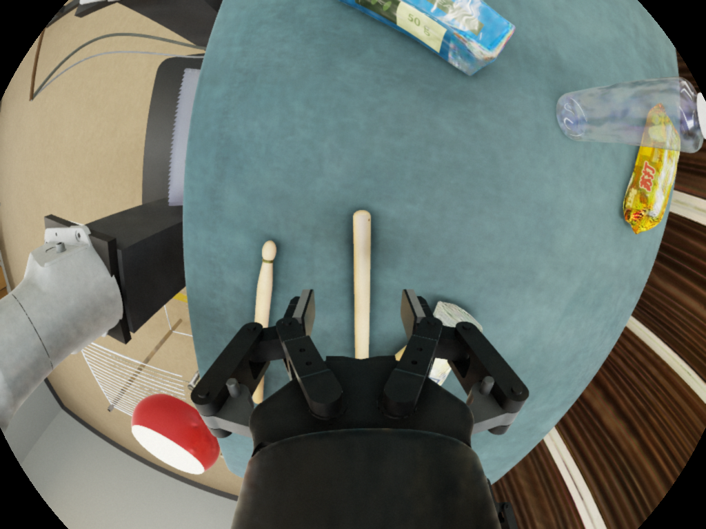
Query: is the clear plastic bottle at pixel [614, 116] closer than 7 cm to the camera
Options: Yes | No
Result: No
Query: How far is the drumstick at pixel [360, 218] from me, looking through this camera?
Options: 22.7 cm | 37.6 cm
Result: 22.7 cm
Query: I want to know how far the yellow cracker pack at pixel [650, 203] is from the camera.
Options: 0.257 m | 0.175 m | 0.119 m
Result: 0.175 m
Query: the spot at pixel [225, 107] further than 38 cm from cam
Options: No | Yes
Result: No
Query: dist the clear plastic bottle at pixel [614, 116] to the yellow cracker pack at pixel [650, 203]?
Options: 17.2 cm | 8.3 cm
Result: 17.2 cm
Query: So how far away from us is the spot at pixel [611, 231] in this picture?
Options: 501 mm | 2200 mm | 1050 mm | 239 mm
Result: 239 mm
